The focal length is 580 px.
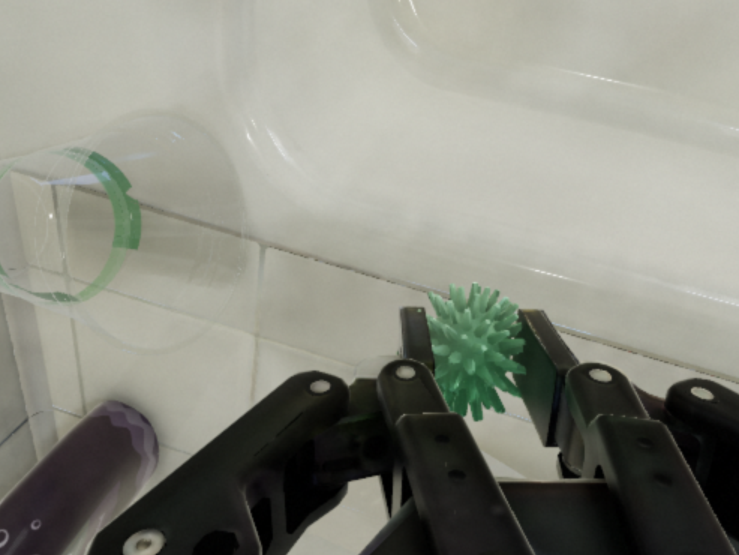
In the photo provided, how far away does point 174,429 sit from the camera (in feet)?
1.17

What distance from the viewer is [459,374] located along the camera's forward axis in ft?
0.52

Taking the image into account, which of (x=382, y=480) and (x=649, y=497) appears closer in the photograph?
(x=649, y=497)

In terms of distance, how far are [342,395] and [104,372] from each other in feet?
0.91

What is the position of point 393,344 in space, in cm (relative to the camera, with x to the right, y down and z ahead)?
(1.2, 3.2, 27.9)

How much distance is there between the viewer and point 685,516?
0.08 meters

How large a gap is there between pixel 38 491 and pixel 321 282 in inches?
6.78

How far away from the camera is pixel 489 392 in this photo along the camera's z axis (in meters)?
0.16

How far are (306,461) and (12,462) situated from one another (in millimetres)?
336

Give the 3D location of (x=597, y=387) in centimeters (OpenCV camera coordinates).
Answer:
(4.7, 2.3, 12.0)

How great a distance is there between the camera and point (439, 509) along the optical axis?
0.264 ft

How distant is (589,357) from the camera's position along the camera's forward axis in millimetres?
255

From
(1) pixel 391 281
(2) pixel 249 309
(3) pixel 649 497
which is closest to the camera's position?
(3) pixel 649 497

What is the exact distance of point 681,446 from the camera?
0.384 feet

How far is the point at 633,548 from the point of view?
80 mm

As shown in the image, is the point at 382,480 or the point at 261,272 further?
the point at 261,272

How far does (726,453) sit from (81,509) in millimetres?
295
